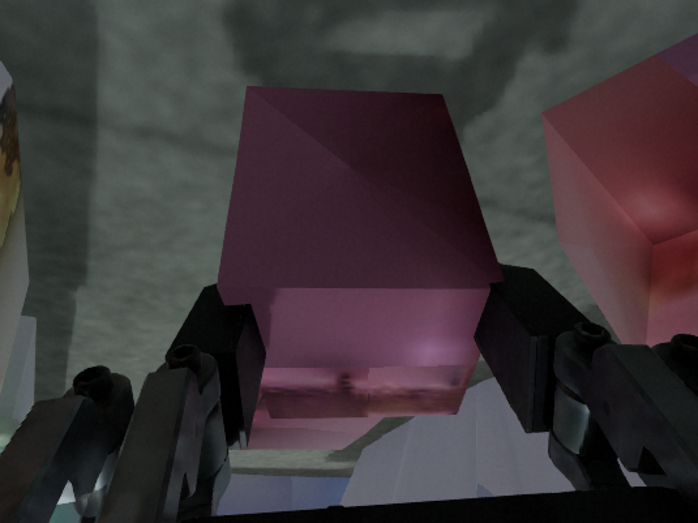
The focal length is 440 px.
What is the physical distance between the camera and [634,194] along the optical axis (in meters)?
0.130

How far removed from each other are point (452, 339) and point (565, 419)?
1.58 inches

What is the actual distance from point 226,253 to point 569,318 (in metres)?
0.068

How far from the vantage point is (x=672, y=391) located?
2.25 inches

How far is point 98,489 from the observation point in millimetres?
69

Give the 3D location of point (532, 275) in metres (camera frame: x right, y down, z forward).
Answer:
(0.041, 0.001, 0.103)

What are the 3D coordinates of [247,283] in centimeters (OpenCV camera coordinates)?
(-2.1, 0.3, 9.1)

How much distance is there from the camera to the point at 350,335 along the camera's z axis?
11.1cm

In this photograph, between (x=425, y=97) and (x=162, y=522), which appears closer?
(x=162, y=522)

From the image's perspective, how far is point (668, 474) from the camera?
2.11 inches

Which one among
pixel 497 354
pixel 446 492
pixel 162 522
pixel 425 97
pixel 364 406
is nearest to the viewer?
pixel 162 522

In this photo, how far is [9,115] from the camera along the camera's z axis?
0.120 metres

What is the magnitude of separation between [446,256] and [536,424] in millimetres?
35

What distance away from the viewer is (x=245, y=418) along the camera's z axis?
88 millimetres

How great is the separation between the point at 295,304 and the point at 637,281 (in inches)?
4.55

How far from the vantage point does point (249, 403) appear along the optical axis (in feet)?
0.303

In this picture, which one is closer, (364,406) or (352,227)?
(352,227)
